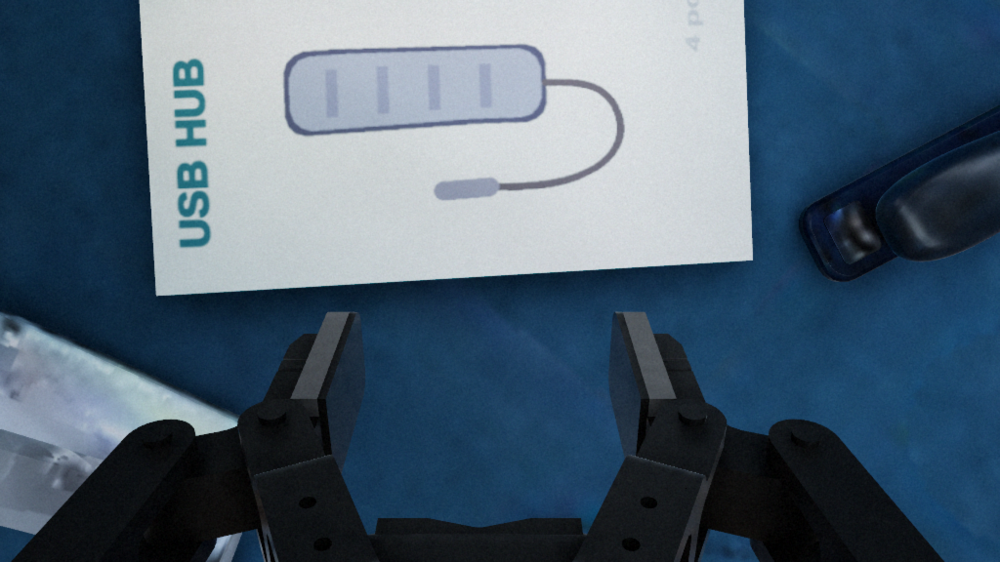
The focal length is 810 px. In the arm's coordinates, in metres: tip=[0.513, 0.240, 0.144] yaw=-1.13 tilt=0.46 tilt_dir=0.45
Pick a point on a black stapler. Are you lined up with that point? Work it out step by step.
Black stapler: pixel (964, 165)
Going straight down, the gripper lands at: (492, 327)
Error right in the image ≈ 0.134 m
Error up in the image ≈ 0.048 m
Image right, in the arm's axes = (cos(yaw), sin(yaw)) = (cos(-1.13), sin(-1.13)) = (0.427, -0.904)
Image up, in the arm's axes = (-sin(yaw), cos(yaw)) = (0.904, 0.427)
Move = error right · image right + error up · image up = 0.134 · (0.427, -0.904) + 0.048 · (0.904, 0.427) = (0.101, -0.101) m
Target = tip + move = (0.513, 0.240) + (0.101, -0.101) = (0.614, 0.139) m
Distance to move = √(0.101² + (-0.101)²) = 0.143 m
Lined up (within 0.02 m)? 0.143 ≥ 0.02, so no
